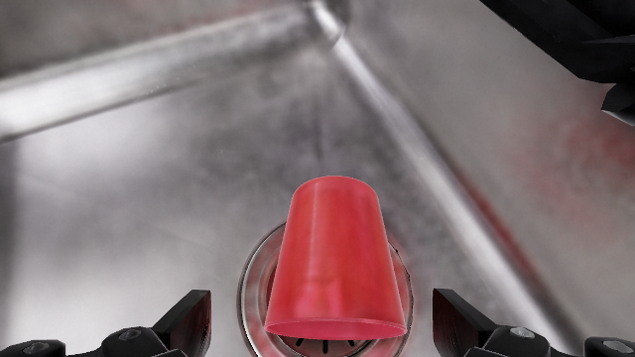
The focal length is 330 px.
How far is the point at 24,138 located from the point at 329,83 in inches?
10.75

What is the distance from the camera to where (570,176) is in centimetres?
16.4

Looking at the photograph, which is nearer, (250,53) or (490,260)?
(490,260)

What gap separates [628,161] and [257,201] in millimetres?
213

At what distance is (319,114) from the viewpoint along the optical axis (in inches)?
11.70

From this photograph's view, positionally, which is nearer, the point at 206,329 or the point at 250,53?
the point at 206,329

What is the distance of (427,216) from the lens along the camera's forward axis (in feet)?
0.802

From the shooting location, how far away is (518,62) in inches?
6.68

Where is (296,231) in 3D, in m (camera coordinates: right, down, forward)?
(-0.012, 0.030, 0.187)

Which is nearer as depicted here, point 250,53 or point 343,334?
point 343,334

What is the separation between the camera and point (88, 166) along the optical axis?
27.3 cm

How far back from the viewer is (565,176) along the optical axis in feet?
0.545

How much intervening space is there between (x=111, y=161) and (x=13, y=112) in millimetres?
106

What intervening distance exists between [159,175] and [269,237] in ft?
0.349

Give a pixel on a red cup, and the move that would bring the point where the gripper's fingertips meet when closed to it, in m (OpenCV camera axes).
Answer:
[347,267], offset (0.013, -0.009, 0.024)

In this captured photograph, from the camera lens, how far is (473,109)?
0.690 ft

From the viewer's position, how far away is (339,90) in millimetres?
310

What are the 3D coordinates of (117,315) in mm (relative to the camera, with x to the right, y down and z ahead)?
(-130, 89, 216)
